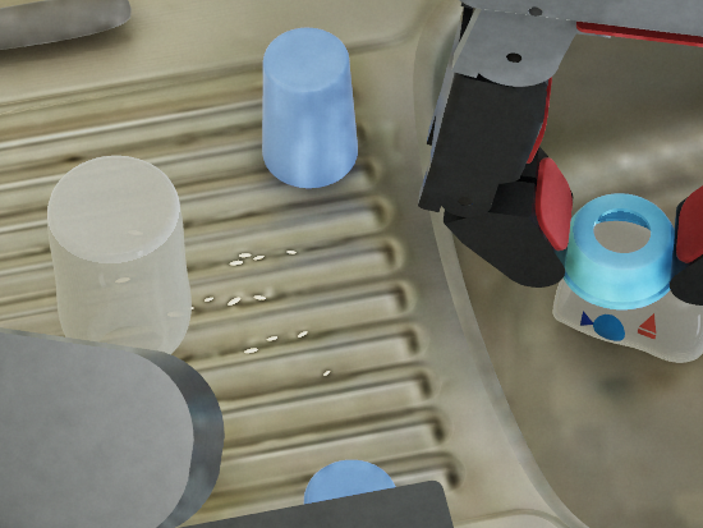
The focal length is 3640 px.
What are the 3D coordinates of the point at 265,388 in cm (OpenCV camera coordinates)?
(-3.6, 5.2, 153.1)

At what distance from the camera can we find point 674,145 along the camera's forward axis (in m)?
1.798

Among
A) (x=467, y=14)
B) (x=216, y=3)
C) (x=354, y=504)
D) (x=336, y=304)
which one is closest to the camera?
(x=354, y=504)

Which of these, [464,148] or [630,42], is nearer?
[464,148]

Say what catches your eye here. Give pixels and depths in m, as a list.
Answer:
- blue bottle collar ring (625, 278): 1.480 m
- light blue cup (321, 101): 1.545 m
- bottle brush (68, 13): 1.628 m
- translucent container (125, 206): 1.454 m

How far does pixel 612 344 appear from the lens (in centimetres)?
175.2

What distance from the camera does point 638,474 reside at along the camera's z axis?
1708 millimetres

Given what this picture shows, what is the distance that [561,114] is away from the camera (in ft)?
5.765

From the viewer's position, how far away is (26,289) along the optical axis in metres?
1.563

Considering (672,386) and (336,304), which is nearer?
(336,304)

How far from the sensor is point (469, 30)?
4.484ft

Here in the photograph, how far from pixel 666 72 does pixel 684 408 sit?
0.538 feet

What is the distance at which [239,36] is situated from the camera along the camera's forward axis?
64.73 inches

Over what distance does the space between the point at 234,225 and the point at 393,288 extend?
0.253ft

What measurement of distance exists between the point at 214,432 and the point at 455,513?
2.279ft

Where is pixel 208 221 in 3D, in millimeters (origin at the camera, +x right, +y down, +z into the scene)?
(-62, -18, 1584)

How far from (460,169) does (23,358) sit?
0.663 metres

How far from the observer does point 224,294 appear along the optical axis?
1.559 metres
